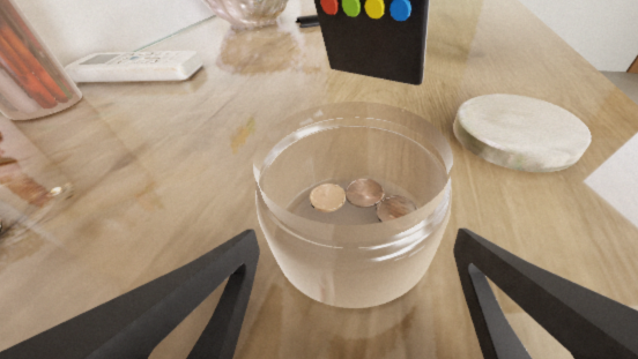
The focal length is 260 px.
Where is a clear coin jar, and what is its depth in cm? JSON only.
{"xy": [317, 141], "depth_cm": 15.0}
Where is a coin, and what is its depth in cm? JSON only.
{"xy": [371, 192], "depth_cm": 15.9}
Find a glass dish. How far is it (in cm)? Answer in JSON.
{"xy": [249, 0], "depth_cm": 40.5}
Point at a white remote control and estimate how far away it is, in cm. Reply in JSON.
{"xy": [153, 64], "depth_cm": 29.4}
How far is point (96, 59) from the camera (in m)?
0.311
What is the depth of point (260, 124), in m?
0.230
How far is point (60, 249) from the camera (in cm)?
14.4
